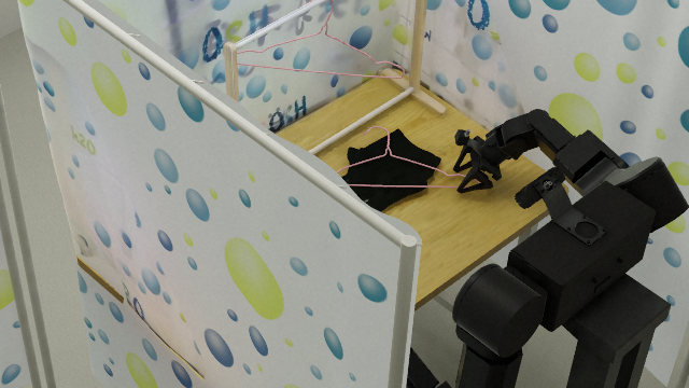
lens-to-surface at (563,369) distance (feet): 12
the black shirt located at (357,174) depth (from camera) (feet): 10
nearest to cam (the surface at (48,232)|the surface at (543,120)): surface at (543,120)
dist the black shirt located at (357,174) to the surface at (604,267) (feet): 3
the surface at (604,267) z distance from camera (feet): 7
